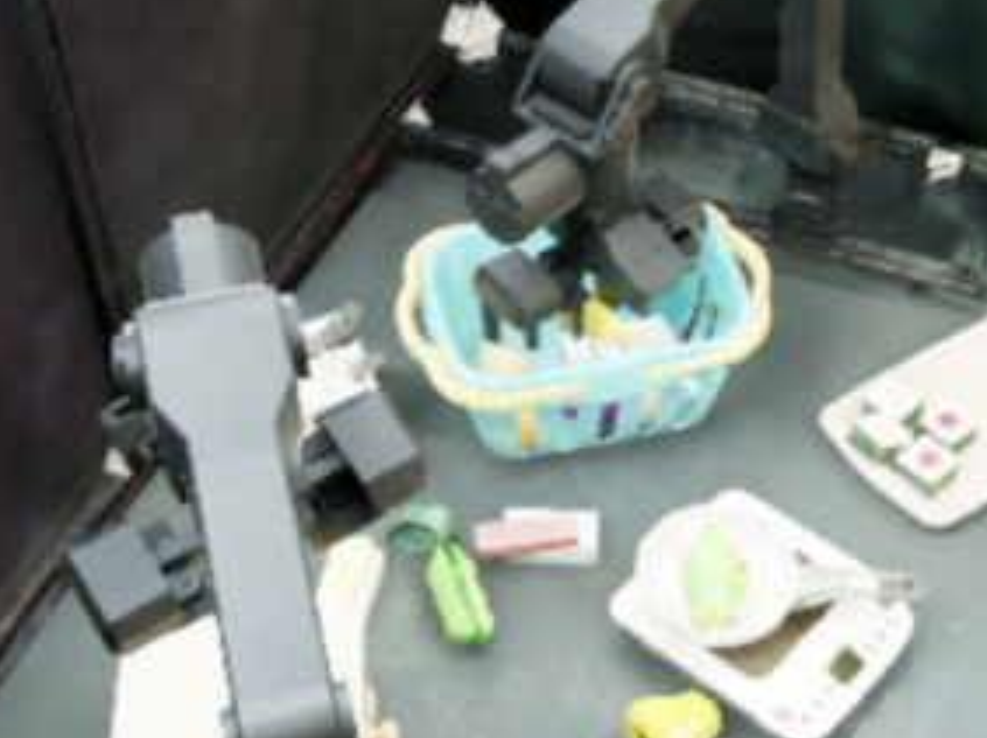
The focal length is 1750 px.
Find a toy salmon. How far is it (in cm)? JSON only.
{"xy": [547, 533], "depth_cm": 130.2}
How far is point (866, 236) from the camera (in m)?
1.613
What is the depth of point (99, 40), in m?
1.173
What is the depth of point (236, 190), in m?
1.412
